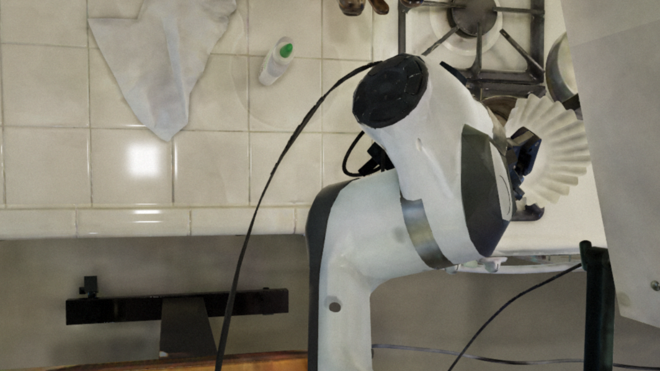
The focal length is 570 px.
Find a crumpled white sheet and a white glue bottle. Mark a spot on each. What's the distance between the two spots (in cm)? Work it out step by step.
Crumpled white sheet: pixel (160, 74), depth ~ 81.1 cm
White glue bottle: pixel (268, 75), depth ~ 77.4 cm
Gap in the image plane ~ 15.6 cm
Depth gap = 81.1 - 77.4 = 3.7 cm
Total distance = sqrt(gap in the image plane**2 + depth gap**2) = sqrt(15.6**2 + 3.7**2) = 16.0 cm
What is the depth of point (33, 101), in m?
0.78
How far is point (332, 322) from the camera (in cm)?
44.6
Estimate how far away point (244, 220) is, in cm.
85.4
